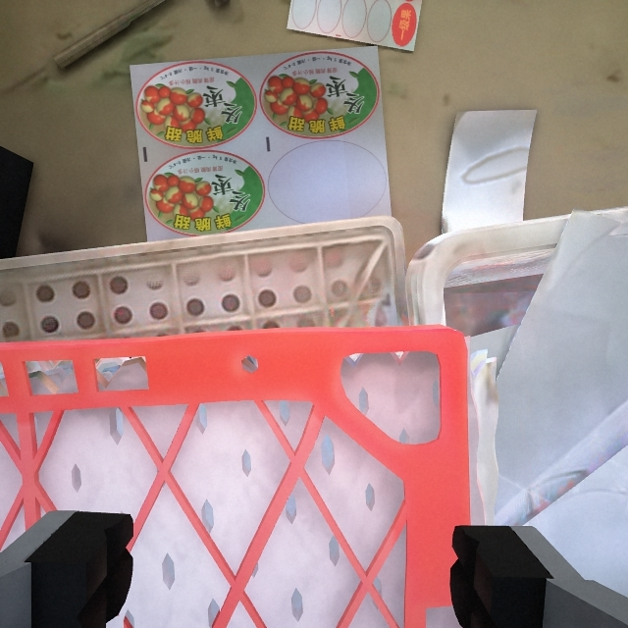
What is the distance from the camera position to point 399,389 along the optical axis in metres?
0.151

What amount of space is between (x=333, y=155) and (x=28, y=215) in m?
0.430

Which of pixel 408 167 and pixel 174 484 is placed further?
pixel 408 167

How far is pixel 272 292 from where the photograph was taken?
0.326 metres

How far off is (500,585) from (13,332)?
367 millimetres

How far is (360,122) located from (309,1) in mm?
178

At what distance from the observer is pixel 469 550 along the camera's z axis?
0.248 ft

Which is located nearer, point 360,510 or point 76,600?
point 76,600

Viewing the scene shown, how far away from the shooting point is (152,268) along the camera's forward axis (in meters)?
0.322

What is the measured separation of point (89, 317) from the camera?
32.3cm

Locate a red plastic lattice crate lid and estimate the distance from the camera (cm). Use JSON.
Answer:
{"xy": [180, 359], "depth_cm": 13.6}

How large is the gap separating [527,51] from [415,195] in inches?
10.03

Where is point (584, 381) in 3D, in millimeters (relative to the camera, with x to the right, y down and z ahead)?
(197, 49, 303)

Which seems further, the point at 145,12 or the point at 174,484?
the point at 145,12

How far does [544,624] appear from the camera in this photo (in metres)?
0.065

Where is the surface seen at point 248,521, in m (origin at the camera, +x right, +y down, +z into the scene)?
(-0.022, 0.071, 0.143)

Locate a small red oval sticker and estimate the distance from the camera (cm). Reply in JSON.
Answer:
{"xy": [403, 31], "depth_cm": 57.7}

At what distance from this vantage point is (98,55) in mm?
573

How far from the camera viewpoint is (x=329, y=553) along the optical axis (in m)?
0.146
